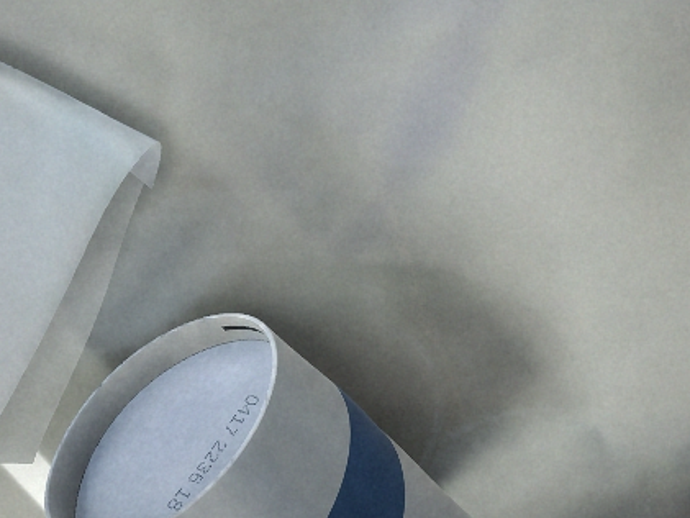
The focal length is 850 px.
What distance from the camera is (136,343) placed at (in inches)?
8.11

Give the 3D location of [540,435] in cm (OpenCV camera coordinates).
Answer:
(6.1, 5.5, 26.4)

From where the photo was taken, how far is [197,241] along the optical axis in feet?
0.633

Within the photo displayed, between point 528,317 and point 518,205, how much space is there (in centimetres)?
3.8

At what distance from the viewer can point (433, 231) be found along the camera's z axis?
0.679ft

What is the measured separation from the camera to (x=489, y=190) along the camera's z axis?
0.204m

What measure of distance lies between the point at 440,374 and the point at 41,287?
4.30 inches

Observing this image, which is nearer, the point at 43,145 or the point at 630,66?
the point at 43,145

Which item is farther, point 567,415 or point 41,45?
point 567,415

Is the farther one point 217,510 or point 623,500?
point 623,500

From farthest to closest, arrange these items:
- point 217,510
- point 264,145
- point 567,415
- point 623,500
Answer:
1. point 623,500
2. point 567,415
3. point 264,145
4. point 217,510

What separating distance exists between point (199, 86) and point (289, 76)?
0.061 feet

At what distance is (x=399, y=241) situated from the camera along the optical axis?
8.12 inches

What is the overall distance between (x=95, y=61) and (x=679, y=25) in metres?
0.127

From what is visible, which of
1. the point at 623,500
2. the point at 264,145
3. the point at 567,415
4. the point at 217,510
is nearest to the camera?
the point at 217,510

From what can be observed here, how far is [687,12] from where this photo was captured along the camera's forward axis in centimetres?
18.7

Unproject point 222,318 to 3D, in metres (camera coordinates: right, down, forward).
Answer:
(-0.028, 0.014, 0.197)

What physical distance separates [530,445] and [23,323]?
15.6 centimetres

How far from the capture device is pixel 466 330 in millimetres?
229

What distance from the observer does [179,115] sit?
0.174 m

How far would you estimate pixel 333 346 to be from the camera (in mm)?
222

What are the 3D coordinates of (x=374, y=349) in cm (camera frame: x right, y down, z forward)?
(0.8, 2.4, 22.6)

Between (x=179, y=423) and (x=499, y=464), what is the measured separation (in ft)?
0.390
